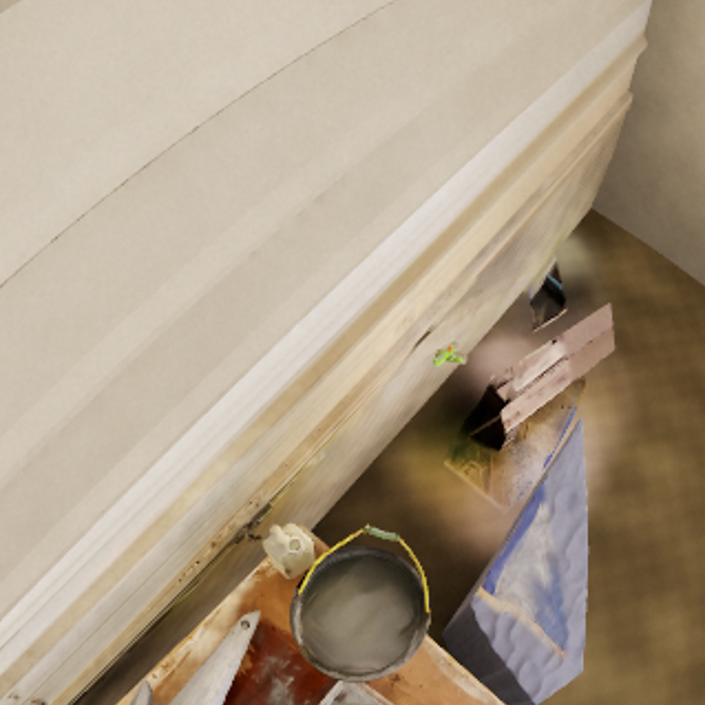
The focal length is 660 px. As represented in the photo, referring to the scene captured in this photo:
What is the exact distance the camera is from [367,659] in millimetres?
1252

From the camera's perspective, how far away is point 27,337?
71.7 centimetres

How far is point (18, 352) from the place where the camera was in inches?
28.20

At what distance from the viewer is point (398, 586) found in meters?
1.335

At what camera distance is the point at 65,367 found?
2.633 feet

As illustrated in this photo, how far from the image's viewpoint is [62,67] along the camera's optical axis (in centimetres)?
56.5

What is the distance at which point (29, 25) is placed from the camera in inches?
19.96

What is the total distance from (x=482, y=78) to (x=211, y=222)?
80.2 centimetres

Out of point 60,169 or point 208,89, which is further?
point 208,89

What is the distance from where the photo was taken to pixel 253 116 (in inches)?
33.34

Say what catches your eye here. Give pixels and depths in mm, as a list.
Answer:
- water bucket [348,602]: 1316 mm

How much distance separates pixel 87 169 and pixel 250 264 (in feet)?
1.358

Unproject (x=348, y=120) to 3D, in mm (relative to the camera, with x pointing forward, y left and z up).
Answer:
(1041, -2, 382)

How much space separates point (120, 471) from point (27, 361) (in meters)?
0.353

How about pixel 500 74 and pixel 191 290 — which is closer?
pixel 191 290

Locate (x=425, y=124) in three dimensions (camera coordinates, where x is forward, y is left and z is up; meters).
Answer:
(1.271, -0.155, 0.457)

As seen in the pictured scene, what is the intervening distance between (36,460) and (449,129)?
1.060 metres

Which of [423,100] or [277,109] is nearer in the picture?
[277,109]
